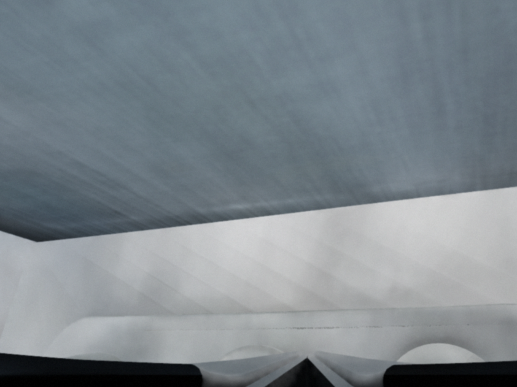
The spot at pixel (160,81) on the left side of the tool?
A. No B. Yes
B
How far should the end effector advance along its axis to be level with the spot at pixel (160,81)?
A. 5.5 cm B. 3.2 cm C. 1.9 cm D. 1.1 cm
B
The spot at pixel (160,81): does the gripper go up or down in its camera picture to point straight at it?
A. down B. up
B
